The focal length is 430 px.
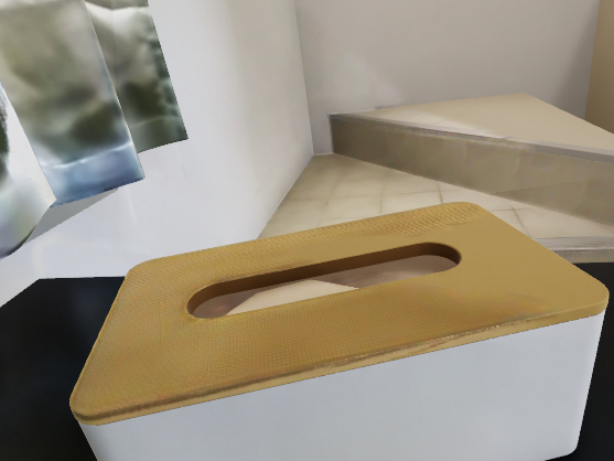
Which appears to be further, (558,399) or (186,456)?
(558,399)

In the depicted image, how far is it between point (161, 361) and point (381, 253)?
12.6 centimetres

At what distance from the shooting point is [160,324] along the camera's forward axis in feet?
0.649

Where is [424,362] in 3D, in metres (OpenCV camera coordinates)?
(0.046, 0.052, 0.169)

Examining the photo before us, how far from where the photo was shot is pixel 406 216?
0.271 meters

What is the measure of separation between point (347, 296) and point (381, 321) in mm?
25

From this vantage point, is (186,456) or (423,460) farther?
(423,460)

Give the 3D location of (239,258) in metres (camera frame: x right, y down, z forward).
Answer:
(-0.039, 0.017, 0.248)

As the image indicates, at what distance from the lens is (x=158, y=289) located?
0.748 ft

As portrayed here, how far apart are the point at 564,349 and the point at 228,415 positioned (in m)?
0.139

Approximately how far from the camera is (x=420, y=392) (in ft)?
0.576

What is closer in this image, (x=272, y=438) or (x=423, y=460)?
(x=272, y=438)

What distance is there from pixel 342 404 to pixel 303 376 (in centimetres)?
2.3

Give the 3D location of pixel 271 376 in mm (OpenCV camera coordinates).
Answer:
(-13, 54, 159)

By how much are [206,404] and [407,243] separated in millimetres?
135

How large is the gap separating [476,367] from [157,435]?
0.421 feet

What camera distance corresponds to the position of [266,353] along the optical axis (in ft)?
0.559

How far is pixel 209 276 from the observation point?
0.767 ft

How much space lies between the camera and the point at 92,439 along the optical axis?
0.160 meters

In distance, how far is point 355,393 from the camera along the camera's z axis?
0.557 ft

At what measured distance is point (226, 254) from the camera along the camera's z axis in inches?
10.08
